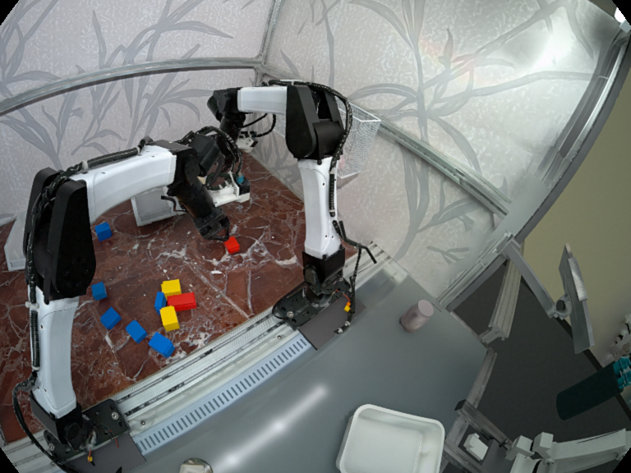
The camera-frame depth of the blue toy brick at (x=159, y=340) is 17 inches.
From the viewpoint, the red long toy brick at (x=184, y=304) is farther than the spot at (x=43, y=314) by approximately 13 inches.
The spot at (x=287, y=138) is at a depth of 17 inches.
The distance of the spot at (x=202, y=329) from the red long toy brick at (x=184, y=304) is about 3 inches.
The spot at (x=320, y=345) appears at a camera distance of 21 inches.
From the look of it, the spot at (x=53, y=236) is 6 inches from the camera.
